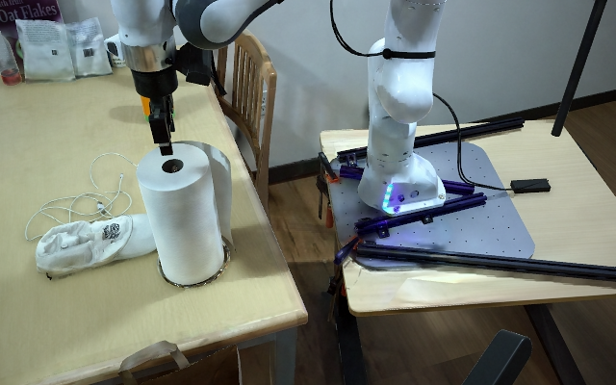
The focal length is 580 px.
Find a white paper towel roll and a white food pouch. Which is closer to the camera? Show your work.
White paper towel roll: at (197, 173), depth ≈ 111.1 cm
White food pouch: at (52, 63), depth ≈ 188.2 cm
Comparison: 111.1 < 188.2
Closer: white paper towel roll
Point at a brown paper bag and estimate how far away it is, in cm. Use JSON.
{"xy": [229, 358], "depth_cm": 111.1}
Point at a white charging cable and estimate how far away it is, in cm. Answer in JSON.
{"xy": [101, 208], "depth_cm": 144.5}
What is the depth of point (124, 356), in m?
1.139
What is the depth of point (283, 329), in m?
1.223
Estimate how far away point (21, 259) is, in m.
1.331
